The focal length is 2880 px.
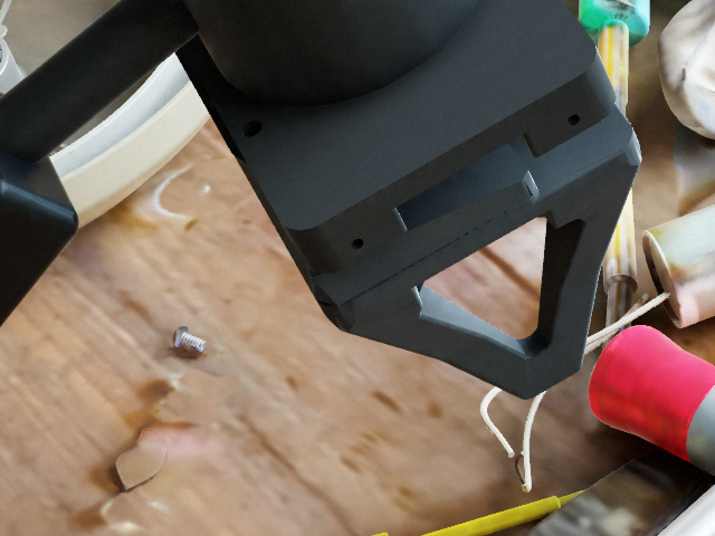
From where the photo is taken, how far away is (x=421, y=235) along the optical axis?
1.750 feet

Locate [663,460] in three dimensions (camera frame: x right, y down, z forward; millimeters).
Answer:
(72, 46, 680)

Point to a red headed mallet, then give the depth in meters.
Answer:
(667, 410), 0.670 meters

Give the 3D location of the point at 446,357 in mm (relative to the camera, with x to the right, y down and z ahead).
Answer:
(18, 18, 577)

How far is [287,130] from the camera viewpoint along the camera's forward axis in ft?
1.743

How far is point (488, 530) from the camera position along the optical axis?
2.231 feet

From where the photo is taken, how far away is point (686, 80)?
0.755 metres

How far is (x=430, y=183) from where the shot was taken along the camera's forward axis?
51.7 cm

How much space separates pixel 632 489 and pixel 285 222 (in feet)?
0.614

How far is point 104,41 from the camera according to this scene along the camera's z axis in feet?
1.741

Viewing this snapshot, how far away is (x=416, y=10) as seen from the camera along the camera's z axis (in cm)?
52.1

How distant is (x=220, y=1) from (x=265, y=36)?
0.034 ft

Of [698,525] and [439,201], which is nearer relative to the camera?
[439,201]

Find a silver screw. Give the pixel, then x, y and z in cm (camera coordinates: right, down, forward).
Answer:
(181,338), at (-4.6, 1.9, 75.3)

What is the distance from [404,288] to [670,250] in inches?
6.98

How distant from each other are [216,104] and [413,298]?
0.052 m

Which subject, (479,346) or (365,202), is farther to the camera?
(479,346)

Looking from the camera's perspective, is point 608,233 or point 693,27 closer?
point 608,233

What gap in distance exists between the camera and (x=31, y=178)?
0.533 meters
